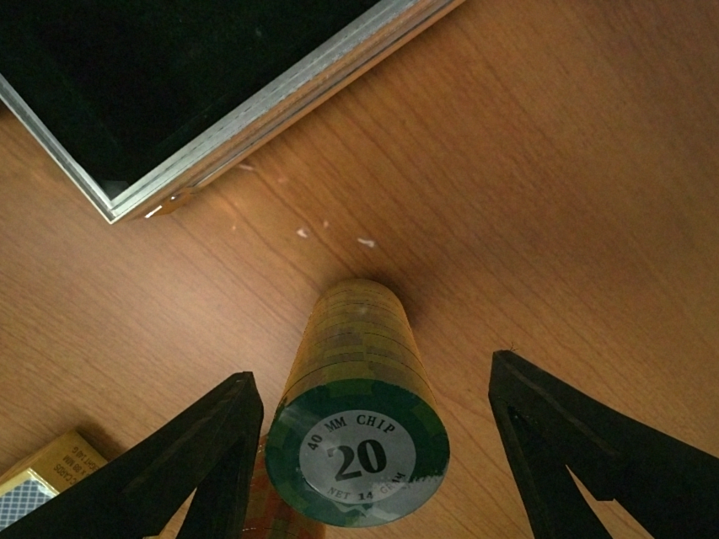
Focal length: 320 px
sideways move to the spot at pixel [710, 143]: Right: 12.6 cm.
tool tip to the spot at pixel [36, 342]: 14.4 cm.
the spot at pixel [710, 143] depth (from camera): 11.9 cm.
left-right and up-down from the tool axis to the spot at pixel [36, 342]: Left: 13.7 cm, down: 1.4 cm.
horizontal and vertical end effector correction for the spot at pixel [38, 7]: Left: 8.4 cm, up: 9.6 cm.
